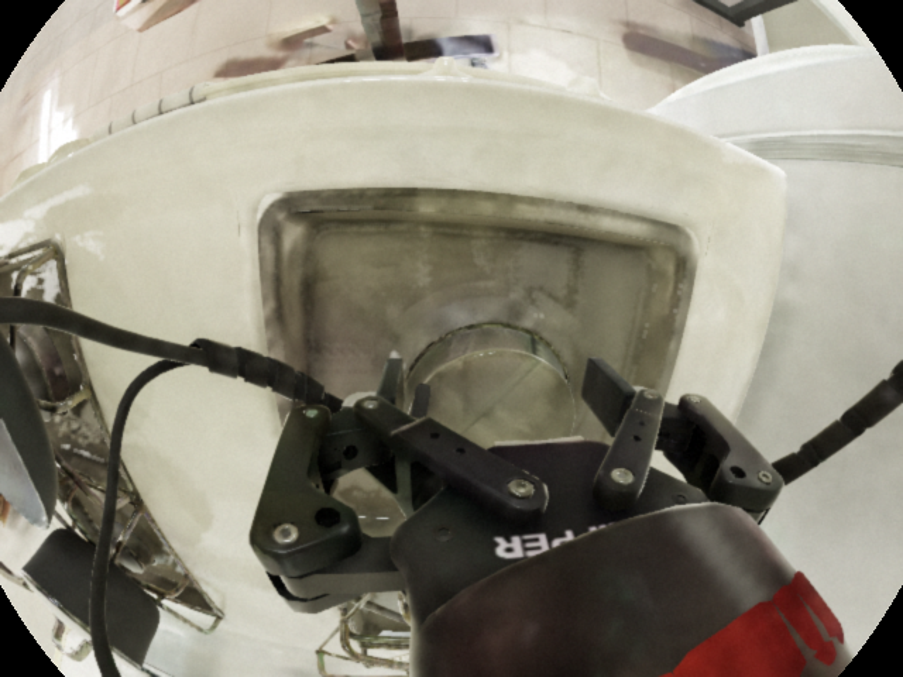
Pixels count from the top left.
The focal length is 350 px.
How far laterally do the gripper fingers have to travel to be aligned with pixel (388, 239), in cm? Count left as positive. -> 5.0
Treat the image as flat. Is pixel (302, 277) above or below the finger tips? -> above
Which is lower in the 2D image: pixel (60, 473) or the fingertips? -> pixel (60, 473)
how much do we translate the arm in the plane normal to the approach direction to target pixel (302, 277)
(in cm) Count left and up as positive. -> (9.5, 4.3)
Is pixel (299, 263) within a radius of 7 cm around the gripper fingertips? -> no
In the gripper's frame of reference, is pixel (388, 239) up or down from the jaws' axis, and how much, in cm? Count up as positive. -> 6.0
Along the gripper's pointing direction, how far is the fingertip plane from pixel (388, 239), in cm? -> 2.1
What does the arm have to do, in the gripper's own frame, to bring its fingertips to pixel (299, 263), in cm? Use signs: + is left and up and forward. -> (9.6, 5.1, 1.8)
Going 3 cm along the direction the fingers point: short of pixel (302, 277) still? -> no
